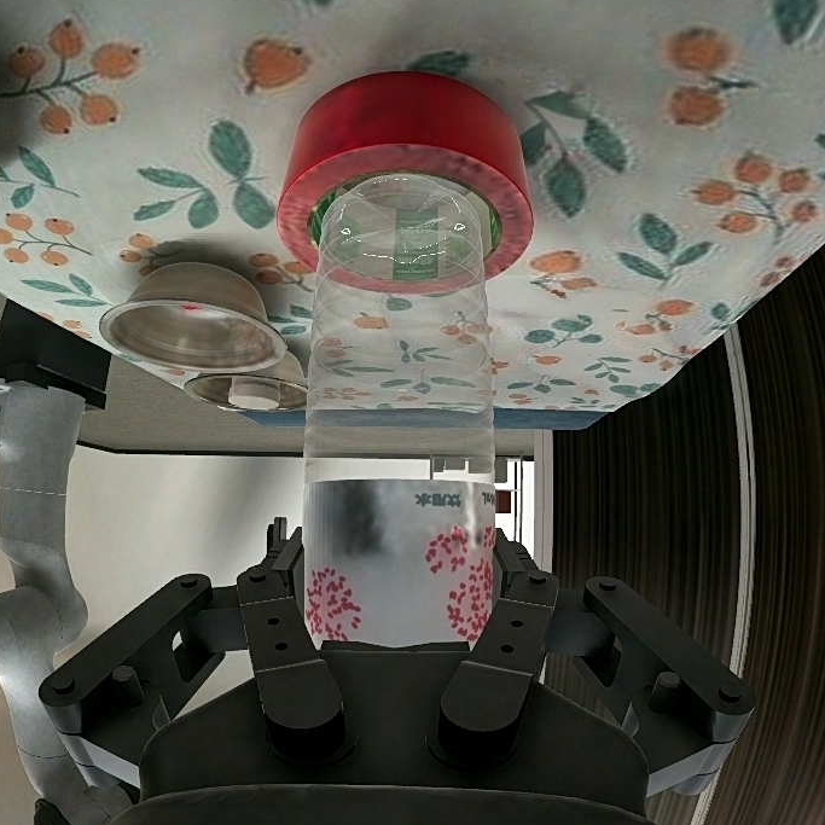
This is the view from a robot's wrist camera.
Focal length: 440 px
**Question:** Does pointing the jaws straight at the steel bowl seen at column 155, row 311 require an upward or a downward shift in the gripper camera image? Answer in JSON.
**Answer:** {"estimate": "up"}

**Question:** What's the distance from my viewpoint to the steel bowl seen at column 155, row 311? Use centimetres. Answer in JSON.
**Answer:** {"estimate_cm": 29.1}

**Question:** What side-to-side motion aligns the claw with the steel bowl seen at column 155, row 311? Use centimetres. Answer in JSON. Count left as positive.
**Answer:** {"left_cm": 18.9}

